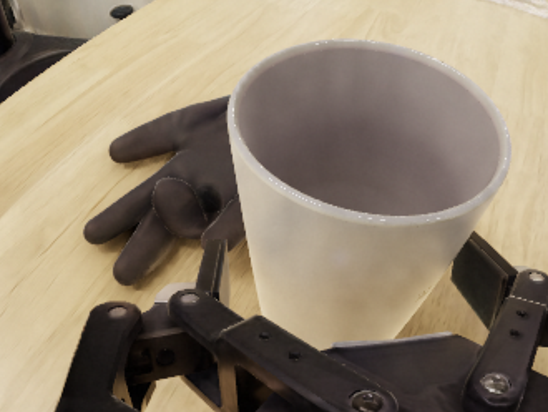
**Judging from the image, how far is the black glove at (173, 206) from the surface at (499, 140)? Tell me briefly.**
6.6 inches or so.

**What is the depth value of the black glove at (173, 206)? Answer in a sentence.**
The black glove at (173, 206) sits about 9.3 inches away.

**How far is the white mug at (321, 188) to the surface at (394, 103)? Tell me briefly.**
2.1 inches or so.

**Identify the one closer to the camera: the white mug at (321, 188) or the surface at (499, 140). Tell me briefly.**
Closer: the surface at (499, 140)

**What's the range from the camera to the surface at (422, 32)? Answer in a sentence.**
The depth is 16.4 inches.

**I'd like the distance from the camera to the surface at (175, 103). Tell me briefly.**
Maybe 13.2 inches.

